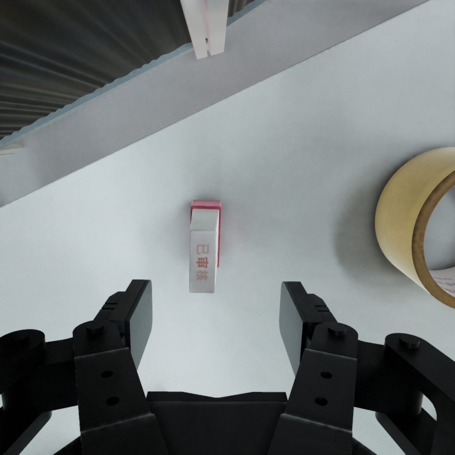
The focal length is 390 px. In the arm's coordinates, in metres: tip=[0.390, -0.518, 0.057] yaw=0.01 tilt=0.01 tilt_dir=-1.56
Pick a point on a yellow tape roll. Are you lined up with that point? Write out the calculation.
Yellow tape roll: at (399, 224)
Going straight down, the gripper lands at: (216, 258)
Gap right in the image: about 0.100 m
Gap up in the image: about 0.018 m
Image right, in the arm's axes = (cos(yaw), sin(yaw)) = (cos(0.01), sin(0.01)) = (1.000, 0.010)
Image up, in the arm's axes = (-sin(yaw), cos(yaw)) = (-0.010, 1.000)
Move = gap right * image right + gap up * image up = 0.100 * (1.000, 0.010) + 0.018 * (-0.010, 1.000) = (0.100, 0.019) m
Target = tip + move = (0.390, -0.518) + (0.100, 0.019) = (0.490, -0.499) m
Distance to move = sqrt(0.100^2 + 0.019^2) = 0.102 m
Lined up (within 0.02 m)? 0.102 >= 0.02, so no
